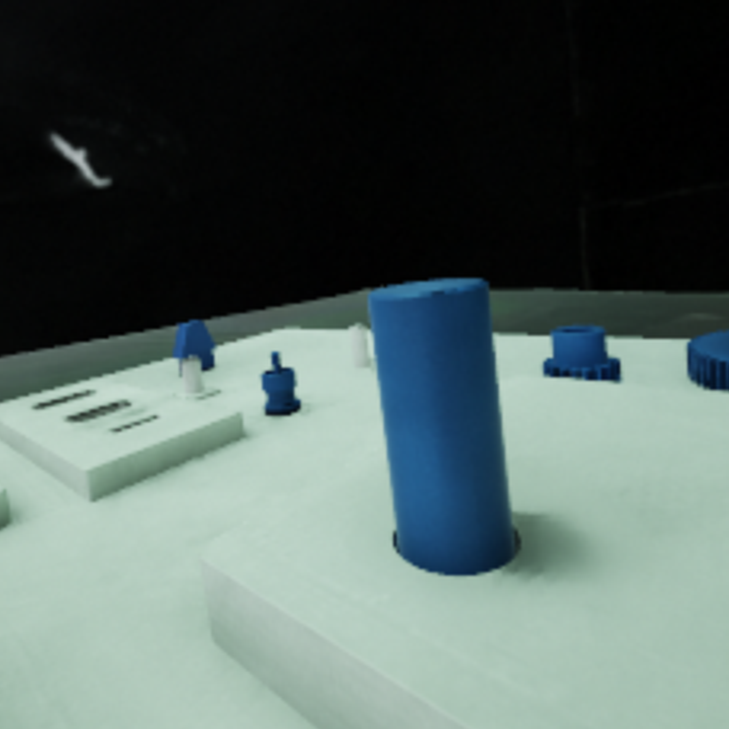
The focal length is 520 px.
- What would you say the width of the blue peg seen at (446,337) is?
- Around 1.5 cm, I'd say.
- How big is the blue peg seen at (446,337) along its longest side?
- Approximately 3.7 cm.
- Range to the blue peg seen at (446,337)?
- The camera is 6.3 cm from the blue peg seen at (446,337).
